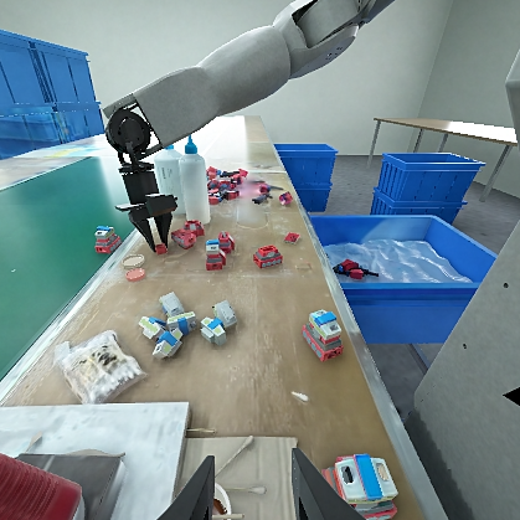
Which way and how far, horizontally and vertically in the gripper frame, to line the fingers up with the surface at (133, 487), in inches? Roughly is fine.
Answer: left 4 in, down 4 in
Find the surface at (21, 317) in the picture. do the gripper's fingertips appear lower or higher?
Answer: lower
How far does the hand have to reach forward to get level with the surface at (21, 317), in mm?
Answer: 278 mm
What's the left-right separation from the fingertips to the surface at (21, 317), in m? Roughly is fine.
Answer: left 0.34 m
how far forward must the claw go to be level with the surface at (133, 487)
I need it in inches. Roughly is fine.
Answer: 4 in
